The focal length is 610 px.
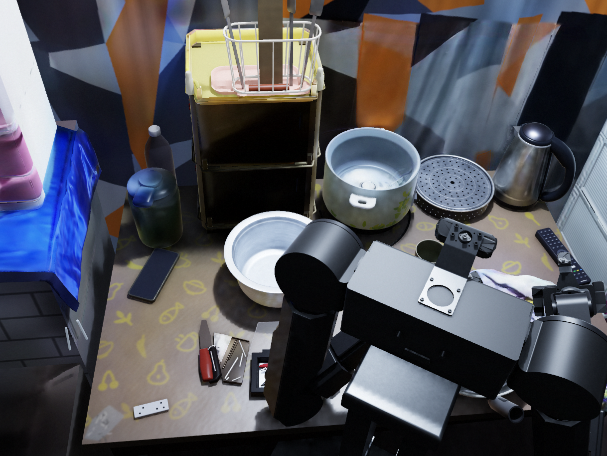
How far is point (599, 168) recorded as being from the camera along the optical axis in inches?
73.07

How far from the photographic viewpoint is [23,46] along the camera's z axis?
1336 millimetres

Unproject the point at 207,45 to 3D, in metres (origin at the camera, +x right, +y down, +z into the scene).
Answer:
(-0.238, -0.450, 1.501)

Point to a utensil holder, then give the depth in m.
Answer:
(225, 81), 1.392 m

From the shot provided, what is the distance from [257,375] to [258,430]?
0.121 metres

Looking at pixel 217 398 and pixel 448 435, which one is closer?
pixel 217 398

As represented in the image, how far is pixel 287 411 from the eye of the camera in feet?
3.944

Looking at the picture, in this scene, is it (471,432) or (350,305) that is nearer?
(350,305)

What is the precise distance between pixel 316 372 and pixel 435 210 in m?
0.741

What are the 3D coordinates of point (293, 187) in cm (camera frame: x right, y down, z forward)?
(-2.6, -10.2, 155.5)

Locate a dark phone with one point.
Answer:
(154,268)

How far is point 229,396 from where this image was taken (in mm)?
1342

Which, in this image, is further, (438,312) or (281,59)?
(281,59)

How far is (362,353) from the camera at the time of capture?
1.192m

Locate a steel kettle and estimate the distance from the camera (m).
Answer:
(530, 145), 1.624 m

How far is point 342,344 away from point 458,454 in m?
1.078

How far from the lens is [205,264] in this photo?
5.208 ft

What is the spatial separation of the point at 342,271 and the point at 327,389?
0.355 m

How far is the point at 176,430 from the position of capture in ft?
4.215

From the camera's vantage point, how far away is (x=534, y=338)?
2.922 ft
